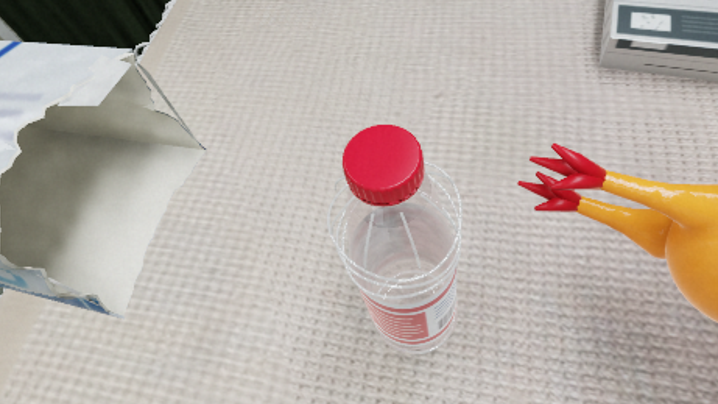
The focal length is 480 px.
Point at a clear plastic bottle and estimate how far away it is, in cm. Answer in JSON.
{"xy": [422, 261], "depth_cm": 23.1}
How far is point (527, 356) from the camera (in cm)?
34.5
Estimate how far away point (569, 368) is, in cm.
33.6
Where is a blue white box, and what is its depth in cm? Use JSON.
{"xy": [22, 175], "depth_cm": 16.0}
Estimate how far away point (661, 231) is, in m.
0.273
